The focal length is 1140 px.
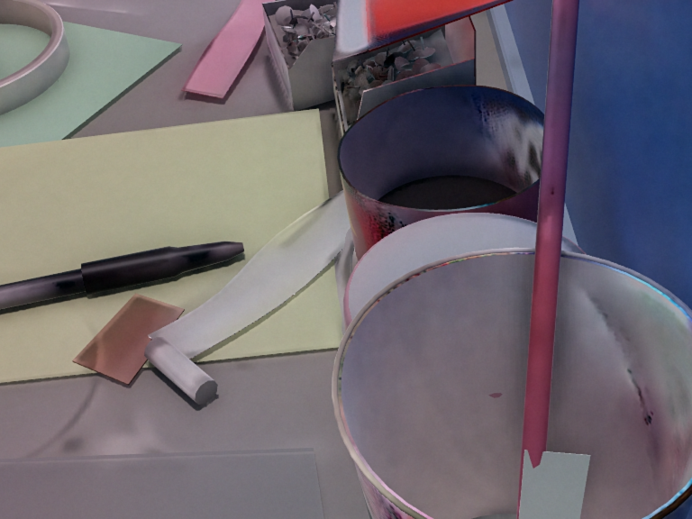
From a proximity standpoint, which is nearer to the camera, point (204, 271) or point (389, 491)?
point (389, 491)

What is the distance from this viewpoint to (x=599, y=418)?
0.258 meters

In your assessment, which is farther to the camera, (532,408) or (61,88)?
(61,88)

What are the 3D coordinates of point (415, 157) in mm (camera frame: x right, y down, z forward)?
(23, -34, 375)

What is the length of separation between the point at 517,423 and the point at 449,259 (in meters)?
0.051

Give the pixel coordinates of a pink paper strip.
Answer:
(221, 75)

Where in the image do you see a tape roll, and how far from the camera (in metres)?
(1, 103), 0.446 metres

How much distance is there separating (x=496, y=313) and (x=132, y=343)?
13.7cm

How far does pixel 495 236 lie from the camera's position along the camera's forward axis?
0.995 ft

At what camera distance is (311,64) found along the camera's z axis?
1.394ft

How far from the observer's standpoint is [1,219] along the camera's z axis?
0.396 meters

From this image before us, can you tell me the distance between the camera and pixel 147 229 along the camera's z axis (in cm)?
38.6

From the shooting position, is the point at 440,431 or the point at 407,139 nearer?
the point at 440,431

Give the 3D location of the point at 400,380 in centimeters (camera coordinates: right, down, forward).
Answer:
(1.2, 2.6, 24.9)

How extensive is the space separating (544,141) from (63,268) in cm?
19.8

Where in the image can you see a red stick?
[554,195]

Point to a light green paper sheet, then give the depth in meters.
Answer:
(90, 85), 0.460 meters

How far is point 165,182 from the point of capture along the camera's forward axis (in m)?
0.406

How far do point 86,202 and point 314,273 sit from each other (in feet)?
0.309

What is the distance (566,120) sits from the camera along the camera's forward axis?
0.750 feet

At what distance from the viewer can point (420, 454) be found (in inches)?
10.44
